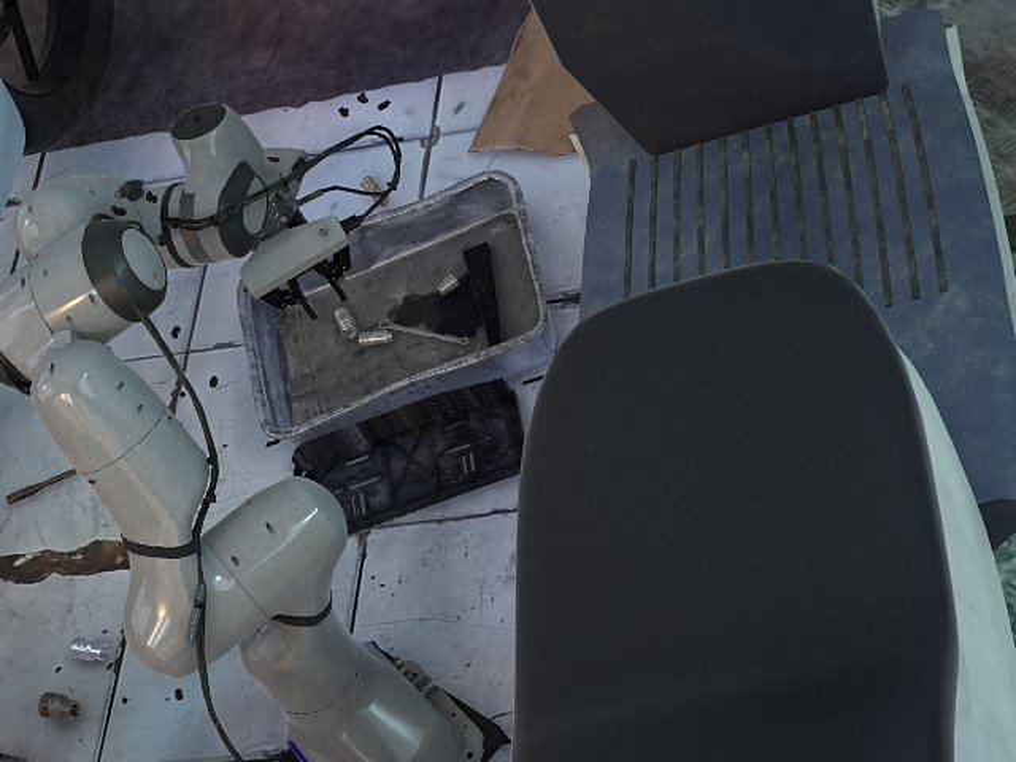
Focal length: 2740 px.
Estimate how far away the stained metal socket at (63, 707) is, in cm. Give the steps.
Actual size ≈ 4.9 cm
Edges: (38, 703), (79, 711)
Size in the image = √((79 - 38)² + (711 - 703)²) = 42 px
Distance from the camera = focal length × actual size / size in the image = 2740 × 4.9 / 42 = 319.7 cm
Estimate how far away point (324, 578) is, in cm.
280.1
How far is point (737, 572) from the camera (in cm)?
204.1
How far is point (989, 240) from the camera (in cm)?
261.8
